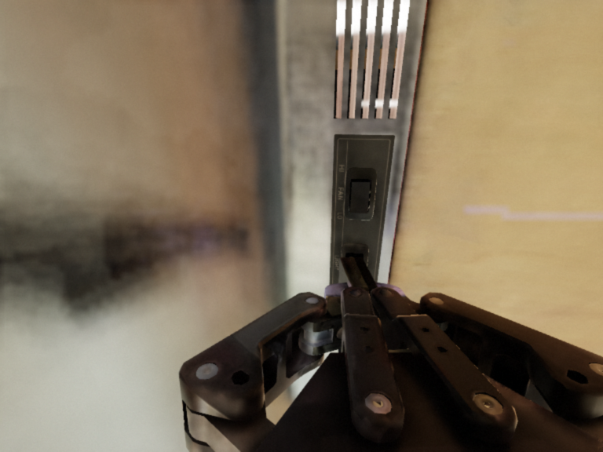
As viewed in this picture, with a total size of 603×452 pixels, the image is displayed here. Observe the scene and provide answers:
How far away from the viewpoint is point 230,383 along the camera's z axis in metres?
0.077

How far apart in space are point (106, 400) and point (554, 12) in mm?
228

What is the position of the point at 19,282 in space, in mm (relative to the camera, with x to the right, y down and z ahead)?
(-73, 15, 78)

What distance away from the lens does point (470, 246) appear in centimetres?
17.5

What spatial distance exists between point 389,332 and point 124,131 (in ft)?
0.357

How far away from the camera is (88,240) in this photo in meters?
0.089

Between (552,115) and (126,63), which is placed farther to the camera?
(552,115)

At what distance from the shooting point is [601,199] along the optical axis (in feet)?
0.495

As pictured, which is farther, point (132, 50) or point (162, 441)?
point (162, 441)

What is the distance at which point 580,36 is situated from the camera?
0.409 feet

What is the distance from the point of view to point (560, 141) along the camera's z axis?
143mm

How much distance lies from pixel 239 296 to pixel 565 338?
0.676ft

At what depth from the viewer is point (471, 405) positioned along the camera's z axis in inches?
2.66

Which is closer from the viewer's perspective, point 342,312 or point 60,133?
point 60,133

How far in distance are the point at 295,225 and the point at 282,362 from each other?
9.4 cm

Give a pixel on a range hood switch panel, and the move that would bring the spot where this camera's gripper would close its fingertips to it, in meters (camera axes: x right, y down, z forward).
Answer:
(381, 147), offset (0.014, -0.067, -0.016)

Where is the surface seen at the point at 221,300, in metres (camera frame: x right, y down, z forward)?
(-0.039, 0.036, 0.147)

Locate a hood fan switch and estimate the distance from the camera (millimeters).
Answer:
(362, 202), 164 millimeters

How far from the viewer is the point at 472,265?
0.590 feet
